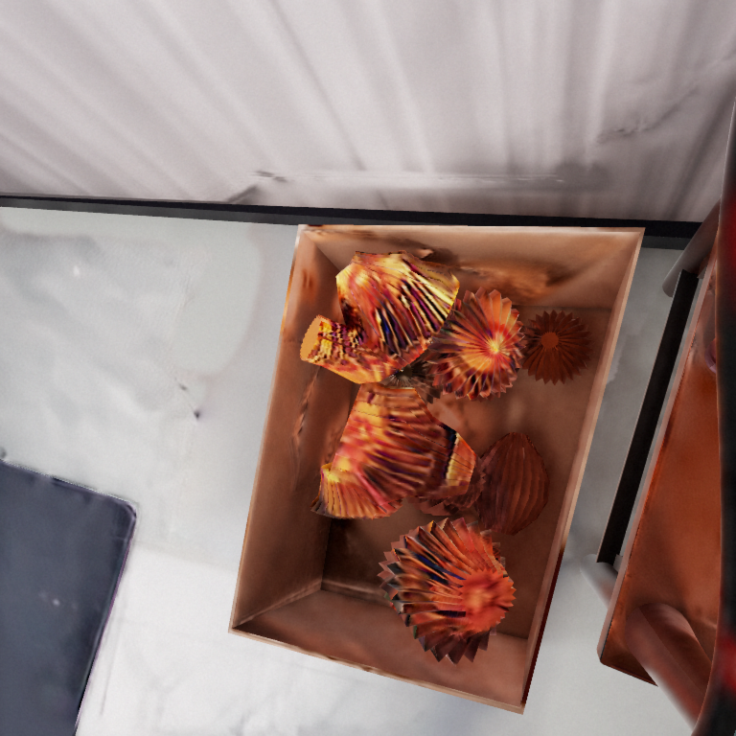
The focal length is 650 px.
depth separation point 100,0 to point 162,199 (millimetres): 487
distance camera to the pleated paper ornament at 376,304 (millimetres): 652
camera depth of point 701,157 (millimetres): 713
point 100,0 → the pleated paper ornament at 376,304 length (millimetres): 384
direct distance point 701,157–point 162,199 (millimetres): 810
